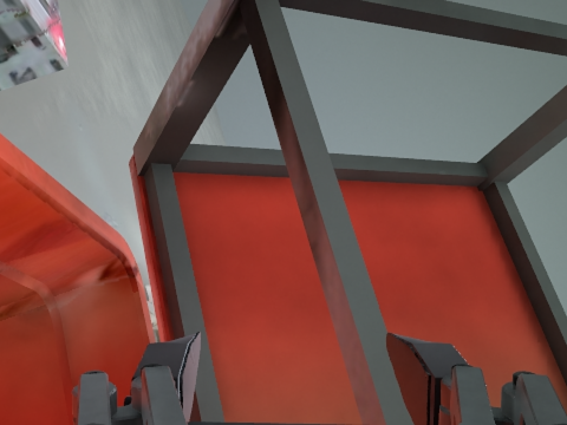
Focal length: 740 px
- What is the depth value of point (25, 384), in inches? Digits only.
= 23
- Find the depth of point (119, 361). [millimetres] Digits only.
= 586
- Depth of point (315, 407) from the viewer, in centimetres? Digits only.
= 53
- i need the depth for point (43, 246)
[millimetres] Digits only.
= 523
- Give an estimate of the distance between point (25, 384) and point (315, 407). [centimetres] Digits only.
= 23
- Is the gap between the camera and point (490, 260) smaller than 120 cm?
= Yes.
